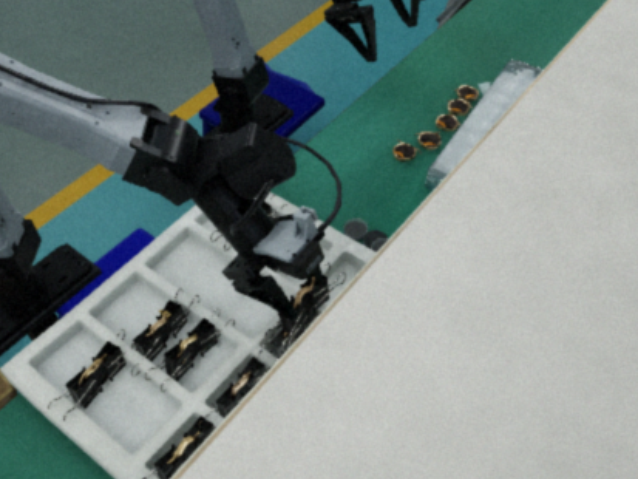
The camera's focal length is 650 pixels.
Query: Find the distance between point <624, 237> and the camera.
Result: 70.9 cm.
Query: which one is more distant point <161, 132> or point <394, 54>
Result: Point <394, 54>.
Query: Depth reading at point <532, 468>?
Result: 55.4 cm.
